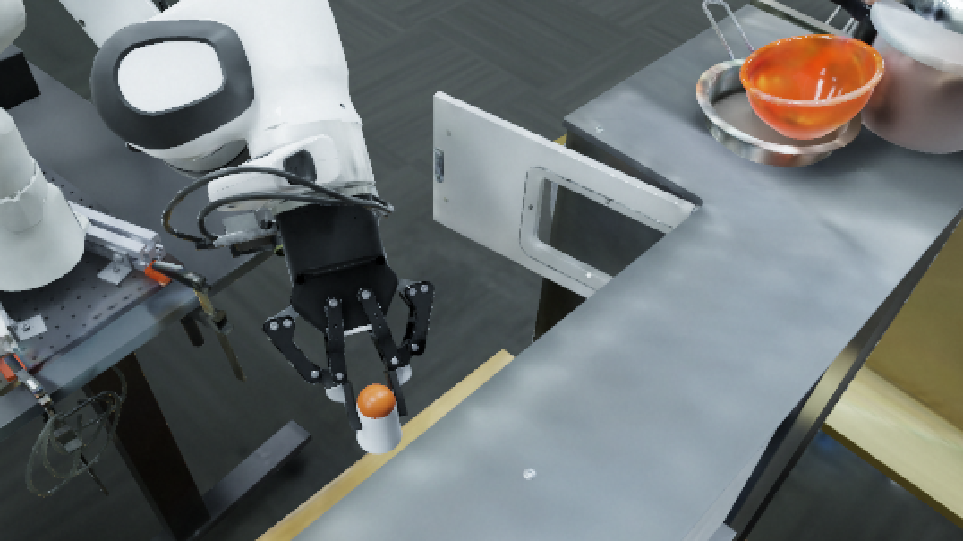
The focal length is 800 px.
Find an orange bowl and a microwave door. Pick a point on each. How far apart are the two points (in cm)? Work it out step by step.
Orange bowl: pixel (781, 92), depth ≈ 69.7 cm
Microwave door: pixel (532, 183), depth ≈ 71.0 cm
Difference across the image ≈ 23.0 cm
Depth difference = 71.0 - 69.7 = 1.3 cm
Total distance = sqrt(difference across the image^2 + depth difference^2) = sqrt(23.0^2 + 1.3^2) = 23.0 cm
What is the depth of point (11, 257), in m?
1.063
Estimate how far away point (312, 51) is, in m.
0.571
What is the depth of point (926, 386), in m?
1.166
